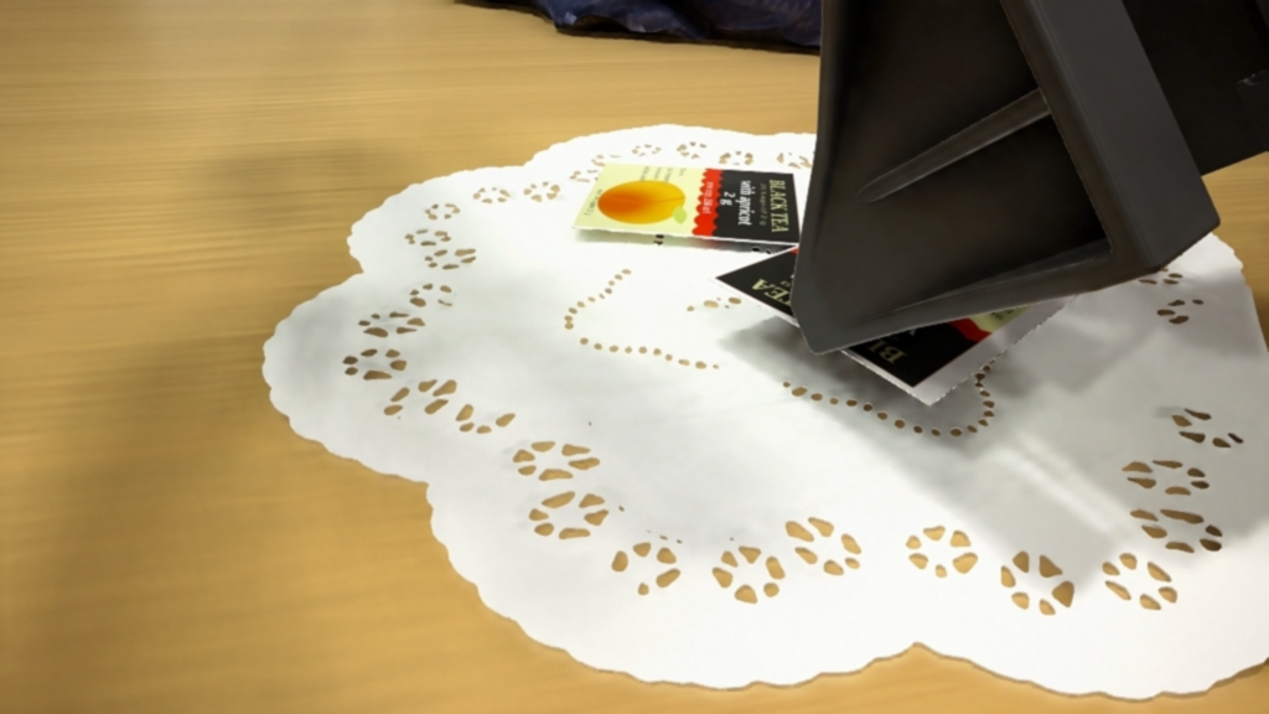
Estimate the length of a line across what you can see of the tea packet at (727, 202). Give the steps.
Actual span ≈ 6.3 cm
Opposite edges: (590, 193), (803, 207)
Span in the image = √((803 - 590)² + (207 - 193)²) = 213 px
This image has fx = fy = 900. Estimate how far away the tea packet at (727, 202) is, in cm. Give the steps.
Depth = focal length × actual span / span in the image = 900 × 6.3 / 213 = 26.6 cm
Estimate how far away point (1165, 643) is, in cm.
13.9
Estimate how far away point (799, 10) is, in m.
0.419
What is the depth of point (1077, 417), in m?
0.189
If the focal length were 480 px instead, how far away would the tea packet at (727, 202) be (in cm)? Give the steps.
Depth = focal length × actual span / span in the image = 480 × 6.3 / 213 = 14.2 cm
